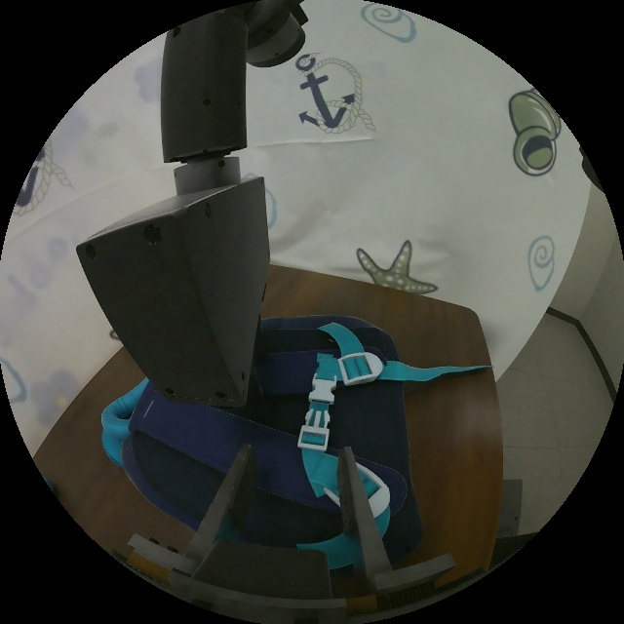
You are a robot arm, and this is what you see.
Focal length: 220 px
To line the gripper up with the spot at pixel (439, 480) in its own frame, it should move 13.8 cm to the right and 9.0 cm down.
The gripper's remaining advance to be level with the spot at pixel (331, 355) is 11.8 cm.
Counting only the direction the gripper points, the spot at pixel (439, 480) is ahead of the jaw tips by 3.5 cm.
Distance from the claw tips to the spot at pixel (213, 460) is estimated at 7.0 cm.
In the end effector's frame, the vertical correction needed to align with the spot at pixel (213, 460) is 2.5 cm down.
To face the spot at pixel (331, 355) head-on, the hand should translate 2.8 cm to the right and 2.9 cm up.
